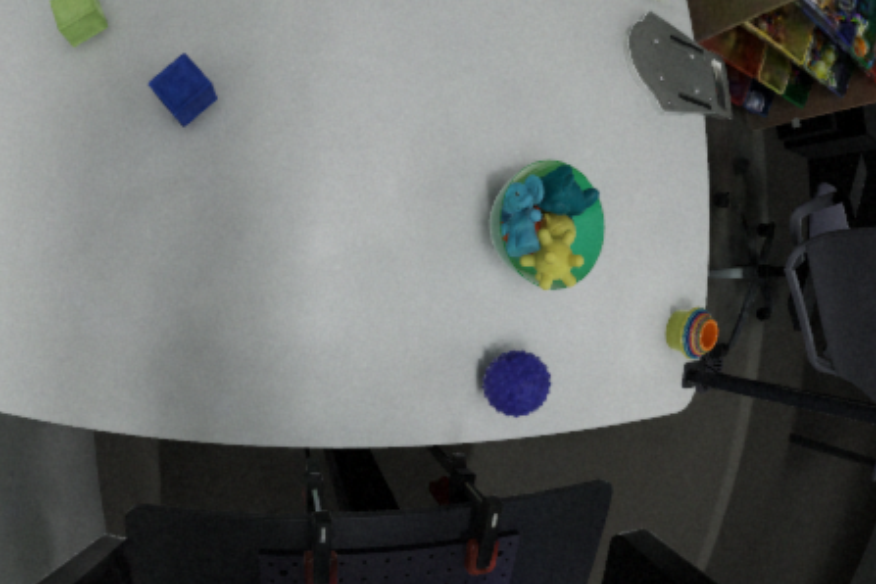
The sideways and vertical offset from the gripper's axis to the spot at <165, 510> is 21.8 centimeters left and 17.0 centimeters down.
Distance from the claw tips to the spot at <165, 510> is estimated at 44.7 centimeters.
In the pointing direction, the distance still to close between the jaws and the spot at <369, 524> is 39.4 centimeters.
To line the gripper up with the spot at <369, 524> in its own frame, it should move 0.3 centimeters left and 18.7 centimeters down.
